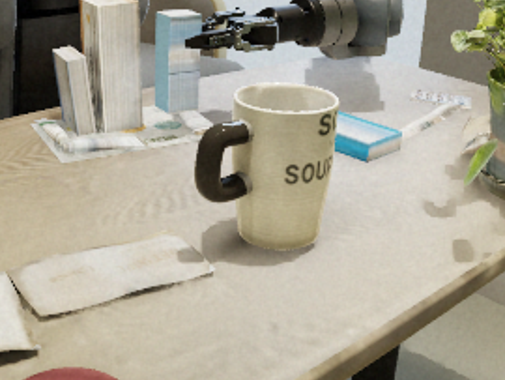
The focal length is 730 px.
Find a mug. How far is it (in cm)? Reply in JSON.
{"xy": [302, 139], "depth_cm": 58.5}
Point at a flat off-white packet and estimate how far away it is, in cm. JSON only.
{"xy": [120, 274], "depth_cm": 56.3}
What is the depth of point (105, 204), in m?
0.69
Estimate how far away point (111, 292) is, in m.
0.54
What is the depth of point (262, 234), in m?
0.63
